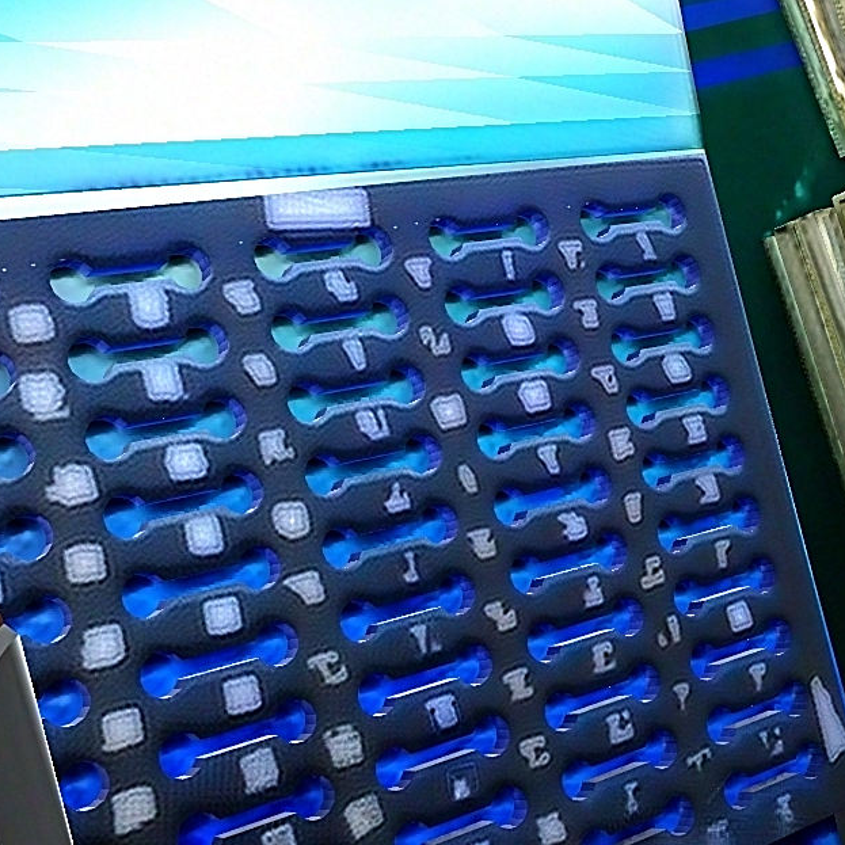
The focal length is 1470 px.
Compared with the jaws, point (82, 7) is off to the left.
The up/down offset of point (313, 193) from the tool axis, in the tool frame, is 71 mm down.
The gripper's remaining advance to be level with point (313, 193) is 338 mm.
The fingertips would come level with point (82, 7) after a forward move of 341 mm.
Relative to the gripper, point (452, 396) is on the left.
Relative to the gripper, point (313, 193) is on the left.
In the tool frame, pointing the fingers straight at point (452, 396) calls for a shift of 43 mm left and 132 mm down.
